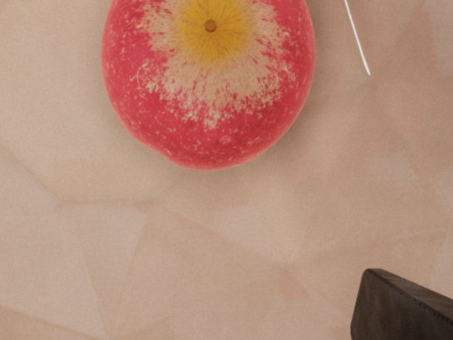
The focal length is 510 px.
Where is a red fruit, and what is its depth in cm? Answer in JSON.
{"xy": [247, 36], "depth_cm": 11.7}
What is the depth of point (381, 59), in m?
0.154
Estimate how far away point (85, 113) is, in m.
0.174
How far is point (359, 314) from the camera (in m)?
0.088
